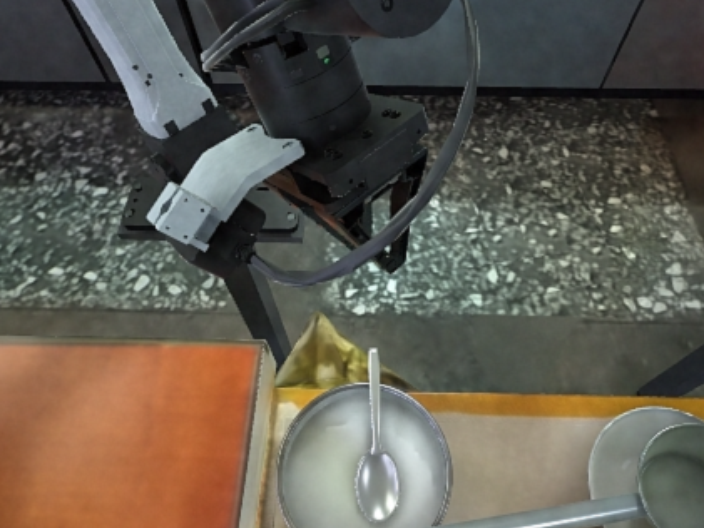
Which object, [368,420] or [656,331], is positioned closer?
[368,420]

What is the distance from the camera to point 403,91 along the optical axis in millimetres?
1720

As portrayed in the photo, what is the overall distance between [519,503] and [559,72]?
124.7 cm

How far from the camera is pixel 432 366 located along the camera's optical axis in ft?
4.186

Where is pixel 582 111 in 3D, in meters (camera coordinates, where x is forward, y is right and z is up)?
(1.676, 0.749, 0.497)

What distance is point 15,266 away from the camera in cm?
145.7

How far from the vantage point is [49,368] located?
20.49 inches

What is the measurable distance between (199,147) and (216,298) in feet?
3.106

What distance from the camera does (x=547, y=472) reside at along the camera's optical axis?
579 millimetres

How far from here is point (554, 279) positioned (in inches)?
54.30

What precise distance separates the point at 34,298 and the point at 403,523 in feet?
4.160

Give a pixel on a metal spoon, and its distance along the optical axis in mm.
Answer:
[377,500], 505 mm

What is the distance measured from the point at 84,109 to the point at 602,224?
1.647 m

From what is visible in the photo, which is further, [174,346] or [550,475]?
[550,475]

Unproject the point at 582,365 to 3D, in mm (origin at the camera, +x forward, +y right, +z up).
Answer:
(1264, 558, -242)

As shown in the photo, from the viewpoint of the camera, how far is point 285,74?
239 mm

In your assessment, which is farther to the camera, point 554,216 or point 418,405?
point 554,216

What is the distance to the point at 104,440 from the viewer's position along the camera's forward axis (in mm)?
485
